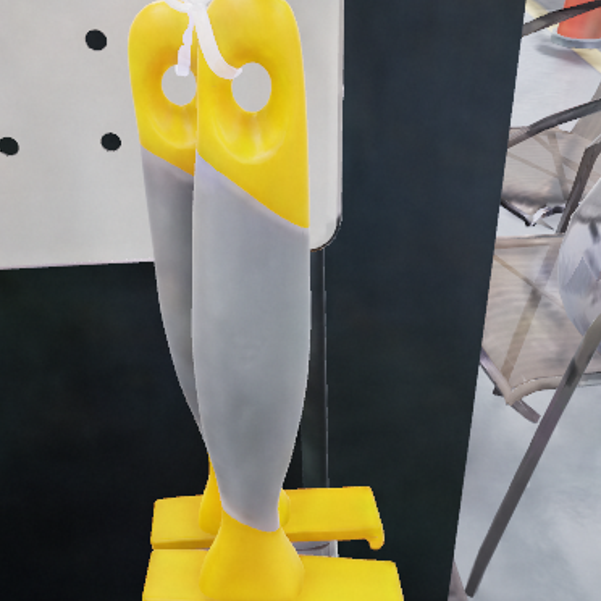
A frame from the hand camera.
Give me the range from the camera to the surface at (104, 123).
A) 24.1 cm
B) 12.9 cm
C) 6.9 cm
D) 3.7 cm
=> A
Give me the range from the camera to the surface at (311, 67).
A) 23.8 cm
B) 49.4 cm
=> A
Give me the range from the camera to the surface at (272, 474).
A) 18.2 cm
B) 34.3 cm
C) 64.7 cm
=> A
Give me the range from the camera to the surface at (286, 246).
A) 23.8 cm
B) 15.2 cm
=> B
